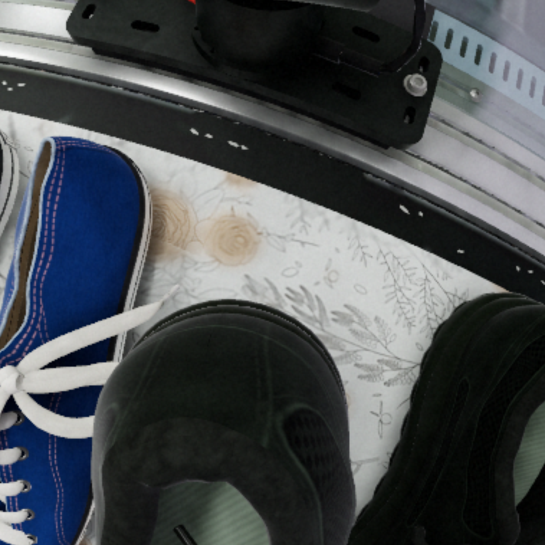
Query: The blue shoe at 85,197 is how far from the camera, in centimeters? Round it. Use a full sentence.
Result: The blue shoe at 85,197 appears at a camera distance of 18 centimeters.
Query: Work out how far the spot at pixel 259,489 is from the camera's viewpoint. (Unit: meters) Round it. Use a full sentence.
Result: Looking through the camera, the spot at pixel 259,489 is about 0.07 meters away.
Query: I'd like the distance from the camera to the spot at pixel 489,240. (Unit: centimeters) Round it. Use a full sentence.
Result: In this image, the depth of the spot at pixel 489,240 is roughly 28 centimeters.
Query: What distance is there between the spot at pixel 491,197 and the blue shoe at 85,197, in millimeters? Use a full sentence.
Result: Measured in 3D, the distance from the spot at pixel 491,197 to the blue shoe at 85,197 is 228 millimeters.
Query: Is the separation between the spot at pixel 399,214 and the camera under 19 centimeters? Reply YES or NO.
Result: NO
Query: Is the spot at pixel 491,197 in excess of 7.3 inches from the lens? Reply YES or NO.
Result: YES
